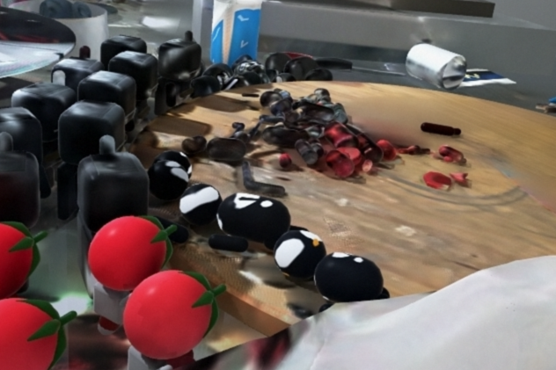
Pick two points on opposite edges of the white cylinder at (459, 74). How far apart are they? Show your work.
Actual size ≈ 3.3 cm
Opposite edges: (454, 89), (465, 58)
Size in the image = √((465 − 454)² + (89 − 58)²) = 33 px
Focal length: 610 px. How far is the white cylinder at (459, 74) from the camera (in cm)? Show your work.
Distance from the camera = focal length × actual size / size in the image = 610 × 3.3 / 33 = 61.0 cm
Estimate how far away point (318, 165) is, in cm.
36.4
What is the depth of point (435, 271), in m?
0.27
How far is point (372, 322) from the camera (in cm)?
20.9
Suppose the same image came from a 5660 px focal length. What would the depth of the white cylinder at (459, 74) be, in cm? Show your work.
Distance from the camera = focal length × actual size / size in the image = 5660 × 3.3 / 33 = 566.0 cm
